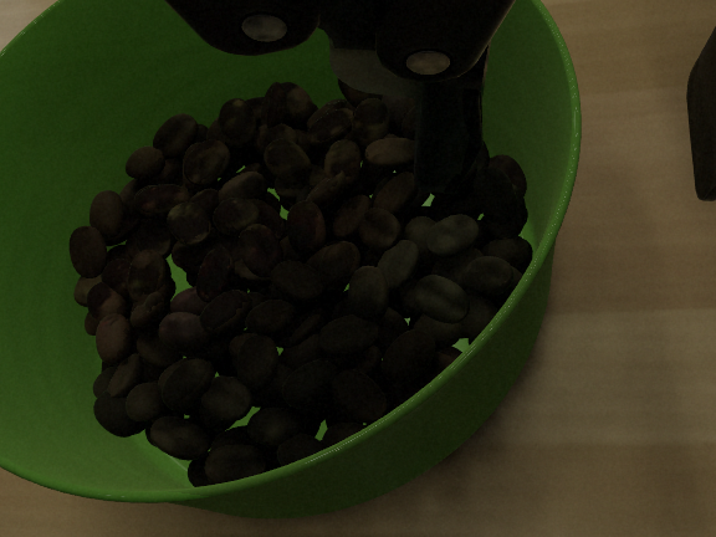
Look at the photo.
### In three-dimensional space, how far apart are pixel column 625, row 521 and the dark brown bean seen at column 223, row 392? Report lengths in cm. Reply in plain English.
I get 7.3 centimeters.

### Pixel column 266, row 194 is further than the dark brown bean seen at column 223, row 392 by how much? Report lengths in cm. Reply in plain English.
It's 3.2 centimeters farther away.

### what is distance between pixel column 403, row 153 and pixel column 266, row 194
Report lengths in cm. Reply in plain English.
It's about 3.3 centimeters.

